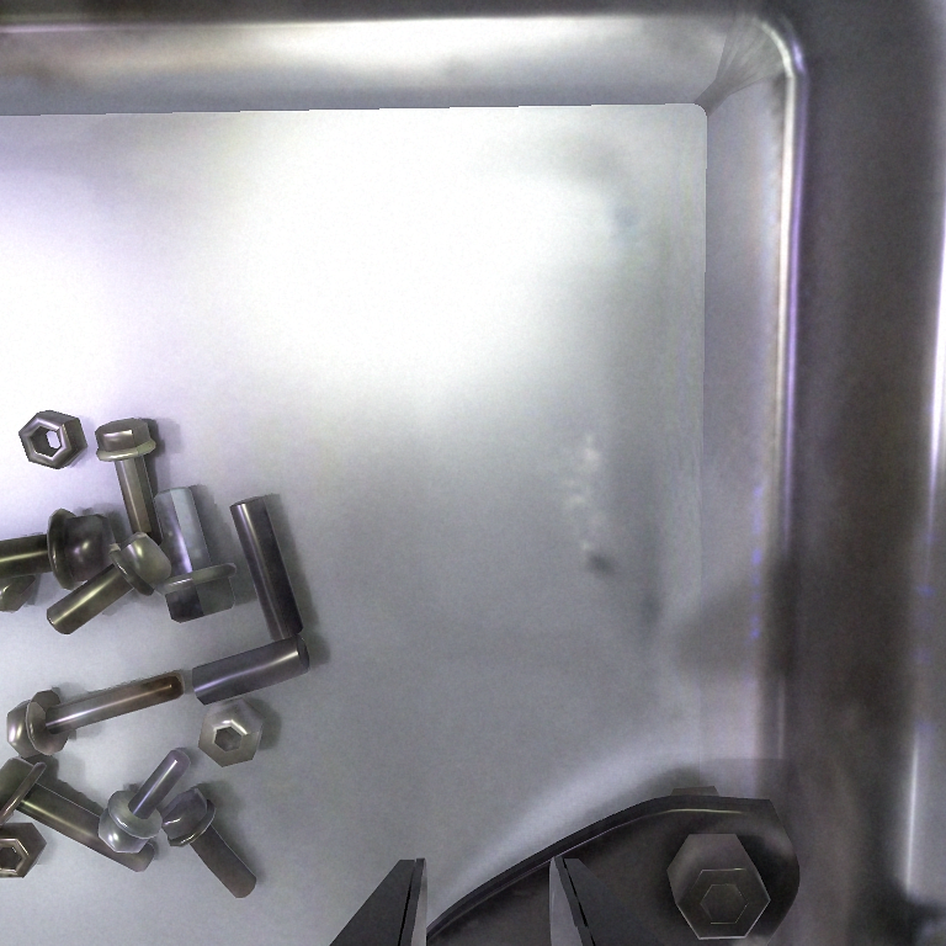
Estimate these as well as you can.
Image up/down needed from the gripper's centerline for the stubby flange bolt near 191,595	Up
the tiny nut near 31,849 left-right offset from the gripper axis	Left: 2.6 inches
side offset from the fingertips to the tiny screw near 144,564	Left: 1.7 inches
